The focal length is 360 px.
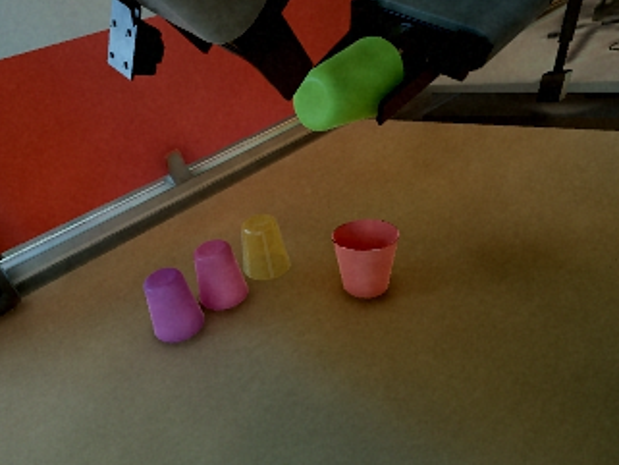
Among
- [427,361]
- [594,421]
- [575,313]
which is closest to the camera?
[594,421]

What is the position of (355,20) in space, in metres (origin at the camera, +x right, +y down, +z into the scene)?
(0.029, -0.220, 0.444)

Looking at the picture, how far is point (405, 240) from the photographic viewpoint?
0.621m

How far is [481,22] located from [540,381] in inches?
12.82

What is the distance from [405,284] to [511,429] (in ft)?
0.666

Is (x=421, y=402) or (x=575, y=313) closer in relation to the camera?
(x=421, y=402)

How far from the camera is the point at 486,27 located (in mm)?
397

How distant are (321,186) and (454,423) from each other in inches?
21.74

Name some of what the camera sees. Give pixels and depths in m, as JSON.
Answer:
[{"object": "pink plastic cup", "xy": [209, 259], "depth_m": 0.465}, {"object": "yellow plastic cup", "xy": [263, 242], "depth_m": 0.527}, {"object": "purple plastic cup", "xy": [166, 307], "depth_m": 0.420}, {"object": "red plastic cup", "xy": [359, 253], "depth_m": 0.456}, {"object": "green plastic cup", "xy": [326, 91], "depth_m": 0.350}]

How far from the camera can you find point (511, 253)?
1.884 feet

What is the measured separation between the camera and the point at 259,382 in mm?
389

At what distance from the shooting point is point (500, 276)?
0.534 metres

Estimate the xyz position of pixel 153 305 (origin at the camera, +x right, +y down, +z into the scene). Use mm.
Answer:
(-210, 99, 420)

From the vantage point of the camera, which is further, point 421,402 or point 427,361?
point 427,361

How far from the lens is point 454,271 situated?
0.549 m

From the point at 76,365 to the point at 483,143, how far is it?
0.887 metres

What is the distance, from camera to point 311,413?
35.9 centimetres

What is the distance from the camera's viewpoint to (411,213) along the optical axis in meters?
0.692
